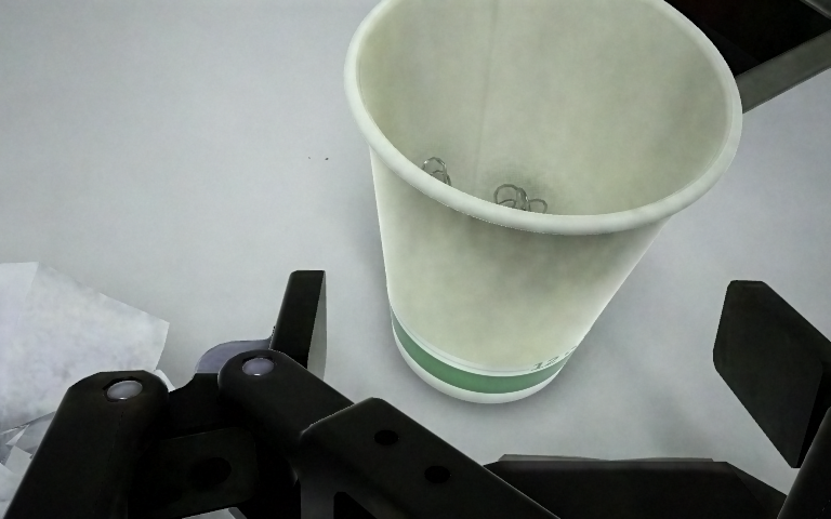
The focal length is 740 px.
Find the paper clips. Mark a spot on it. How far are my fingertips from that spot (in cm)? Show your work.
Where the fingertips would meet: pixel (514, 285), depth ≈ 17.2 cm
Paper clips: pixel (527, 208), depth ≈ 23.3 cm
Ahead = object depth - fingertip depth = 23.3 - 17.2 = 6.1 cm
Right of the fingertips ≈ 1.2 cm
Down from the fingertips ≈ -2.2 cm
Straight-line distance = √(ahead² + right² + down²) = √(6.1² + 1.2² + (-2.2)²) = 6.6 cm
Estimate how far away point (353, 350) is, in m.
0.241
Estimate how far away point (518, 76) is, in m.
0.214
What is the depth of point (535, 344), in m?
0.194
